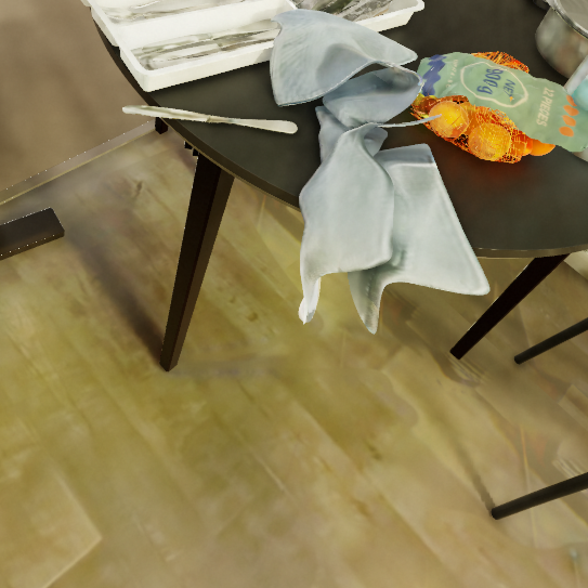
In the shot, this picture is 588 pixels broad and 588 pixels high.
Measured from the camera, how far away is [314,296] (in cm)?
77.8

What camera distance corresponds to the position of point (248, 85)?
2.593ft

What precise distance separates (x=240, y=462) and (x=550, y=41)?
37.89 inches

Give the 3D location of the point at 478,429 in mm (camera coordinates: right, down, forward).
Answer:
(401, 273, 1477)

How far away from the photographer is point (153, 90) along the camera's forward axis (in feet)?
2.408

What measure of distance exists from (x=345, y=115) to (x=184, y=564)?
0.855 meters

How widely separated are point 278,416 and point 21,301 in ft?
1.980

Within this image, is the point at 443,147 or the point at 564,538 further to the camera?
the point at 564,538

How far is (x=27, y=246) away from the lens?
4.534ft

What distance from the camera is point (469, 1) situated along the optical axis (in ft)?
3.419

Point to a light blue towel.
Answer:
(412, 206)

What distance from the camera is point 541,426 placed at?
4.999 feet

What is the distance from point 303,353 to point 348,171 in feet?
2.624

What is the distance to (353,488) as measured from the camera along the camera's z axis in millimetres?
1341

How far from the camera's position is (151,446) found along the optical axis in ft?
4.178

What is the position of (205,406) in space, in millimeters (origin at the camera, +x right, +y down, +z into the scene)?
(-187, 212, 1338)
